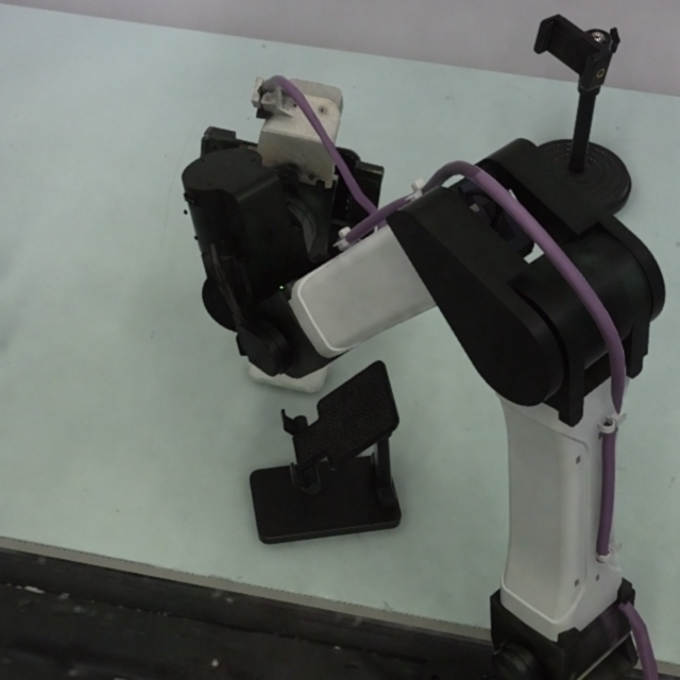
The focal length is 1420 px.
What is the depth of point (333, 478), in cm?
114.9
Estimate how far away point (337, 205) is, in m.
1.18
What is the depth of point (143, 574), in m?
1.11
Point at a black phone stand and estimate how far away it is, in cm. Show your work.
Location: (367, 404)
Edge pixels: (318, 401), (335, 536)
Size in pixels = sqrt((335 - 318)^2 + (536 - 401)^2) = 136 px
Actual size: about 10.8 cm
Depth = focal length * actual size / size in pixels = 1420 * 10.8 / 136 = 112.8 cm
